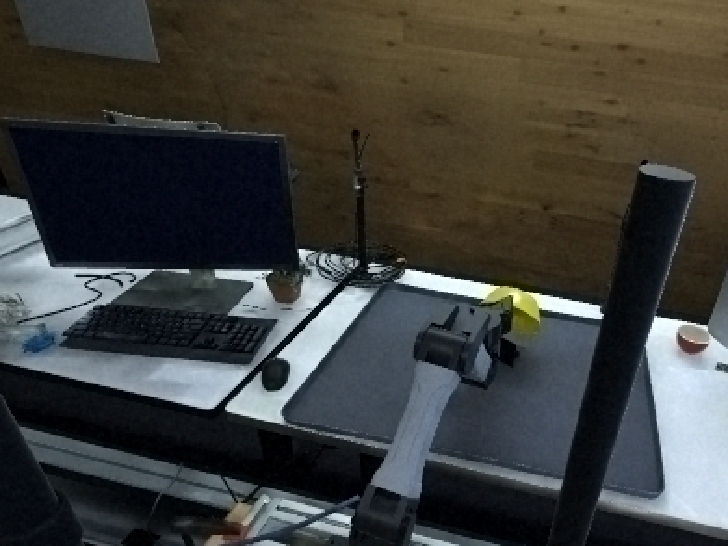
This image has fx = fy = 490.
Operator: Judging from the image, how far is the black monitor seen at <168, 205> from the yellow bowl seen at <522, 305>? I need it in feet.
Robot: 2.9
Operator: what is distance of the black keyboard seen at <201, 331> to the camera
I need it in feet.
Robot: 4.5
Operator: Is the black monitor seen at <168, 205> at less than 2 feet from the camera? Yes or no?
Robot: no
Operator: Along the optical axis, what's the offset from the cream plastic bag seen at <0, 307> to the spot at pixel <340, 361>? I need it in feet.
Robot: -0.7
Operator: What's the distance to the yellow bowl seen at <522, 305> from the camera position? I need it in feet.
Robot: 3.8
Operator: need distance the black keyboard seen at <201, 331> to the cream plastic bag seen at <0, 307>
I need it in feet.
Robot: 1.6
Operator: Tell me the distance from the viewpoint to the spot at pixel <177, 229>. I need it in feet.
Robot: 4.6
